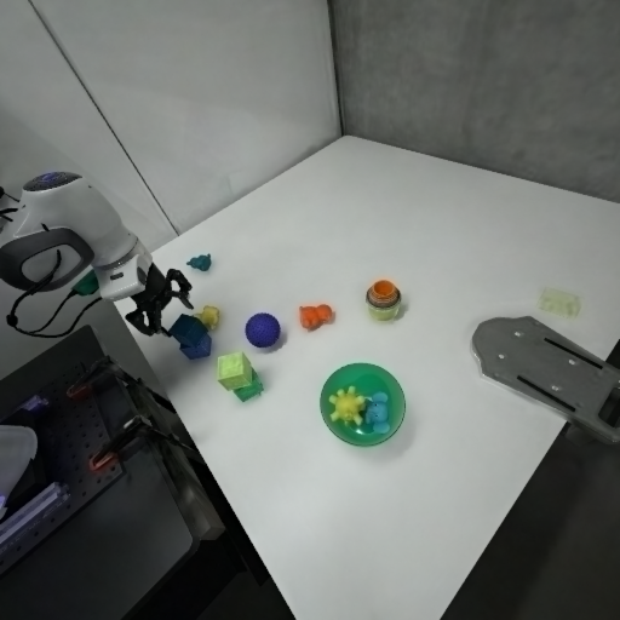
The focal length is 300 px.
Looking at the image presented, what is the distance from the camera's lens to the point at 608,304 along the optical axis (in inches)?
25.41

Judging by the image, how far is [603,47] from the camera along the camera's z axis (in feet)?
2.223

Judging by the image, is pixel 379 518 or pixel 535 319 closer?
pixel 379 518

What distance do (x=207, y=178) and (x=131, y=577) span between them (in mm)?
1103

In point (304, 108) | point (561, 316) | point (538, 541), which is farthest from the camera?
point (304, 108)

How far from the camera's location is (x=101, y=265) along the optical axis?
48.9 cm

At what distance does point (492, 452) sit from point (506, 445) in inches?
1.16

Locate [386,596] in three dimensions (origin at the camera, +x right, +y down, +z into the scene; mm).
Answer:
(112, 418, 432)

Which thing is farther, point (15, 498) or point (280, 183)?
point (280, 183)

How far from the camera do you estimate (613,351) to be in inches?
47.62

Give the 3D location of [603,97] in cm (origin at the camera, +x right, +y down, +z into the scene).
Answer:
(71.7, -51.9, 72.4)

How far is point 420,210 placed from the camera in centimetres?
96.2

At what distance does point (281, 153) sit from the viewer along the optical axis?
1241mm

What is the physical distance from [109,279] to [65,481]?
0.347 meters

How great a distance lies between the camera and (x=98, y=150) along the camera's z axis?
852 mm

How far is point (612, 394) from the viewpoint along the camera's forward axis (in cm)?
53.9

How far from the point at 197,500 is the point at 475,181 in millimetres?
1176
